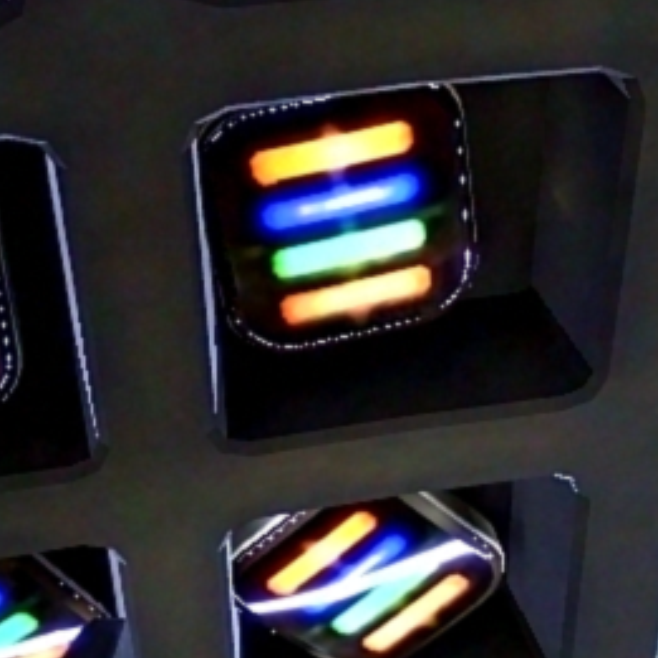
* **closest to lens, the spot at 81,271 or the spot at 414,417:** The spot at 81,271
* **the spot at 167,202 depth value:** 18 cm
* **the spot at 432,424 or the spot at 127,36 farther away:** The spot at 432,424
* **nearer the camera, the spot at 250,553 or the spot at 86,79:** The spot at 86,79
